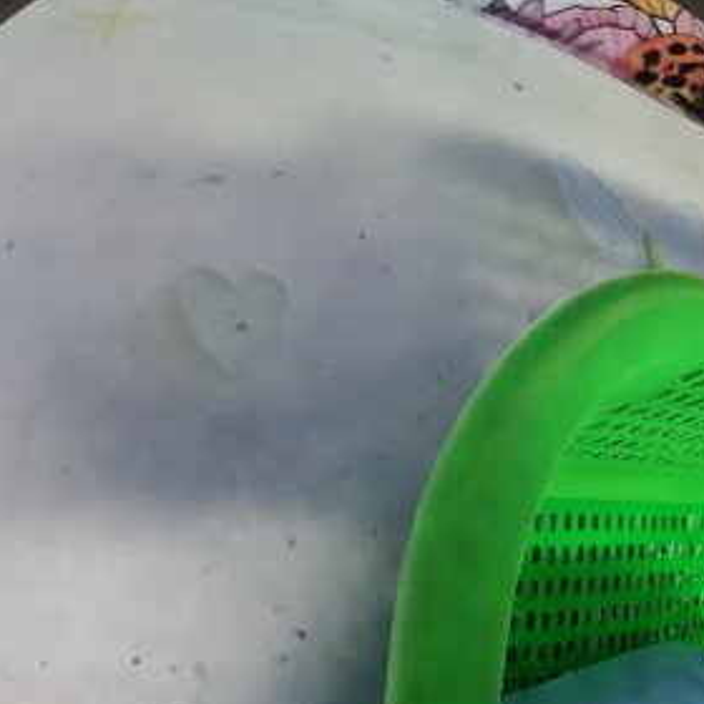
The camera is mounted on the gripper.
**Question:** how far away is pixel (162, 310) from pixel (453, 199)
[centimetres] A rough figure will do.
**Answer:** 11 cm or so.

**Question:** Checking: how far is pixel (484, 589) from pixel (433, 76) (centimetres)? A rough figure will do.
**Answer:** Approximately 21 cm.

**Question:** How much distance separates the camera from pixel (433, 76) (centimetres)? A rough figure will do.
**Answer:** Close to 21 cm.

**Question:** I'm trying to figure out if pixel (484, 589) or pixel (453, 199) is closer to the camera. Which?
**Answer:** Pixel (484, 589), it seems.

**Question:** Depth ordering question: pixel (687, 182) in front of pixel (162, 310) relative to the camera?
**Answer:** no

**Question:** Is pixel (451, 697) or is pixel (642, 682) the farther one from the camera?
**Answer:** Pixel (642, 682) is further away.

